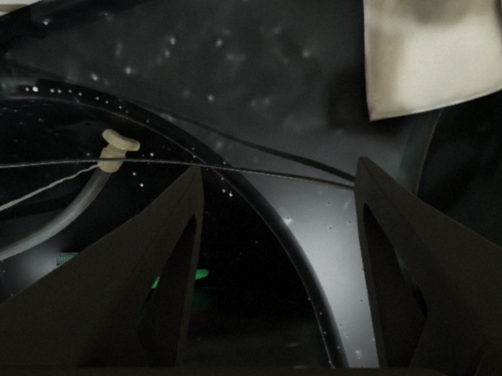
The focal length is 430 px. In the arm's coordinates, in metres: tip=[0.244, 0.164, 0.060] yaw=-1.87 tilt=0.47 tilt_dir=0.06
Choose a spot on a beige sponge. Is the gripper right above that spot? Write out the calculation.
Beige sponge: at (459, 34)
Going straight down, the gripper lands at: (318, 110)
Error right in the picture ≈ 0.078 m
Error up in the picture ≈ 0.047 m
Picture right, in the arm's axes = (cos(yaw), sin(yaw)) = (cos(-1.87), sin(-1.87)) = (-0.295, -0.956)
Picture up, in the arm's axes = (-sin(yaw), cos(yaw)) = (0.956, -0.295)
Move = error right · picture right + error up · picture up = 0.078 · (-0.295, -0.956) + 0.047 · (0.956, -0.295) = (0.022, -0.088) m
Target = tip + move = (0.244, 0.164) + (0.022, -0.088) = (0.266, 0.076) m
Distance to move = √(0.022² + (-0.088)²) = 0.091 m
Lined up (within 0.02 m)? 0.091 ≥ 0.02, so no
